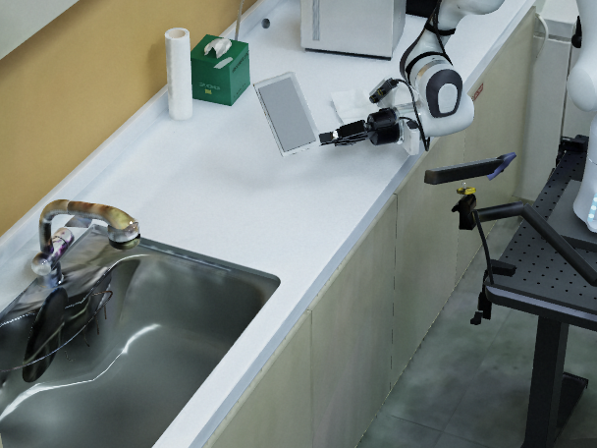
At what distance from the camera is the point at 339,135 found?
3.075 meters

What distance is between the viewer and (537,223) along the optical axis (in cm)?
280.1

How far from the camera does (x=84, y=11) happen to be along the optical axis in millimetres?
2989

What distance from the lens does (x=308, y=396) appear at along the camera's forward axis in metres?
3.035

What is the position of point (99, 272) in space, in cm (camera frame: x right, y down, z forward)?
(-40.9, 10.0, 290.5)

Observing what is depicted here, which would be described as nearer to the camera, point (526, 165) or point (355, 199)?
point (355, 199)

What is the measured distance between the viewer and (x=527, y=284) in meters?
2.962

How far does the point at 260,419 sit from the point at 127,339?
0.385m

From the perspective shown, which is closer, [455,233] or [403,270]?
[403,270]

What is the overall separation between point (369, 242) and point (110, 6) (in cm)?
77.2

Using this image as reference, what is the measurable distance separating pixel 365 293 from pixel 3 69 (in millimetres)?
978

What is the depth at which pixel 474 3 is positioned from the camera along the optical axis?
9.792ft

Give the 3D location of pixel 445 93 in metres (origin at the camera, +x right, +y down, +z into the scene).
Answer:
(0.318, -0.282, 3.066)

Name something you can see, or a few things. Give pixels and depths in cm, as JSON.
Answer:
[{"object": "green tissue box", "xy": [213, 64], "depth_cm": 336.0}, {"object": "white paper roll", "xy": [177, 42], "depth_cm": 324.1}, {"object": "grey rectangular slab", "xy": [280, 93], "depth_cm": 307.6}, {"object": "sink faucet", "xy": [121, 236], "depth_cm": 260.7}]

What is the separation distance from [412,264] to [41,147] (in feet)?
3.371

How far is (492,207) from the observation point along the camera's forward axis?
9.189 feet

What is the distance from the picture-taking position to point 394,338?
352.8 cm
